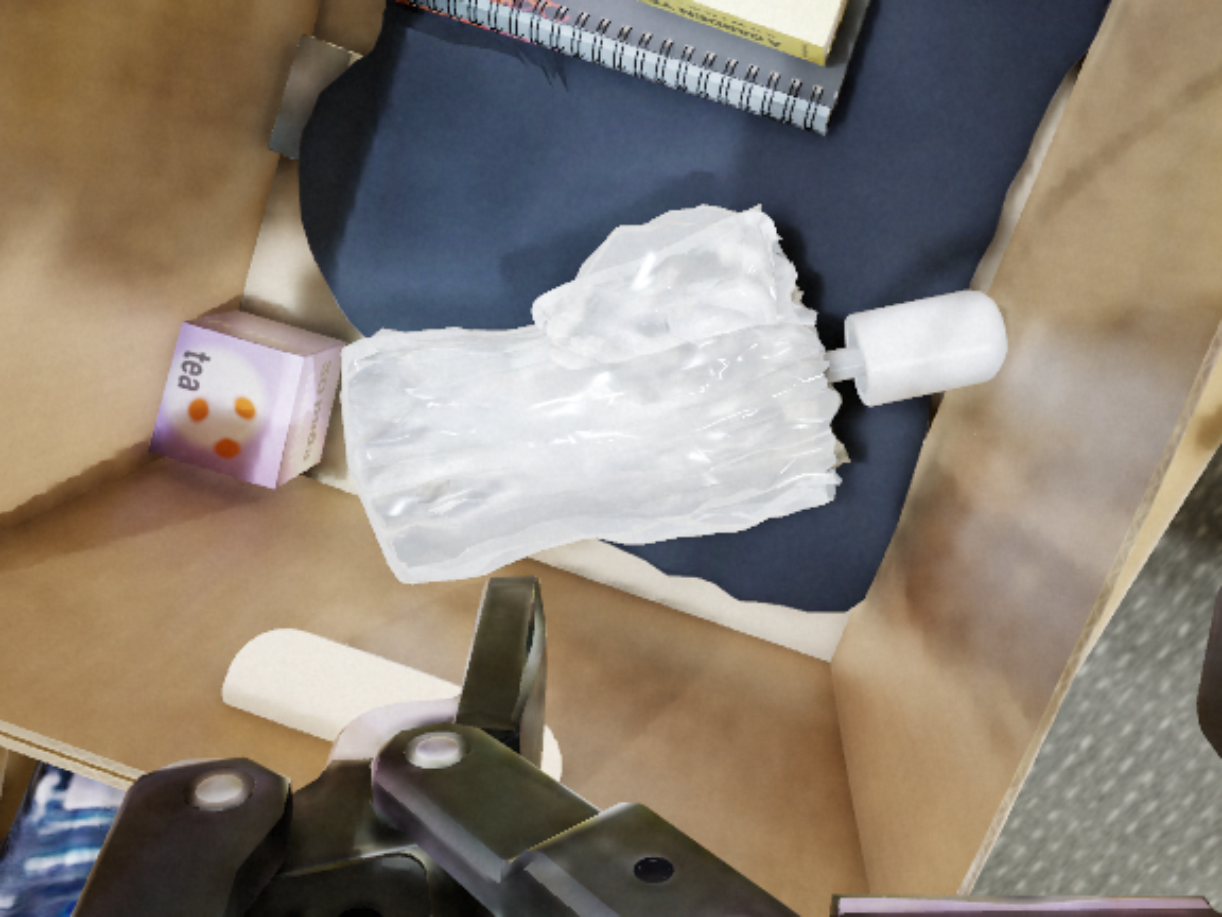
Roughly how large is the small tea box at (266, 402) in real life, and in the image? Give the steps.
Physical size ≈ 7.2 cm
Endpoints: (167, 376), (328, 419)
Apparent size = √((328 − 167)² + (419 − 376)²) = 167 px
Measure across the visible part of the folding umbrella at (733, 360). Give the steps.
Physical size ≈ 23.7 cm
Endpoints: (352, 479), (962, 290)
Apparent size = √((962 − 352)² + (479 − 290)²) = 639 px
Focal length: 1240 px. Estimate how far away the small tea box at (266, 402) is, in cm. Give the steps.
Distance from the camera = focal length × physical size ÷ apparent size = 1240 × 7.2 ÷ 167 = 53.5 cm
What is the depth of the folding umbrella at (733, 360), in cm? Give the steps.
Distance from the camera = focal length × physical size ÷ apparent size = 1240 × 23.7 ÷ 639 = 46.0 cm
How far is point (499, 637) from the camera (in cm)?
14.0
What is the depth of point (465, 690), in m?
0.129
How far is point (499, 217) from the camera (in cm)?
49.6
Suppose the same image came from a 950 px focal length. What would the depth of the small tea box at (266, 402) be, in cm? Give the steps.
Distance from the camera = focal length × physical size ÷ apparent size = 950 × 7.2 ÷ 167 = 41.0 cm
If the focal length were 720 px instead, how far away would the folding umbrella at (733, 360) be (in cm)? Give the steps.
Distance from the camera = focal length × physical size ÷ apparent size = 720 × 23.7 ÷ 639 = 26.7 cm
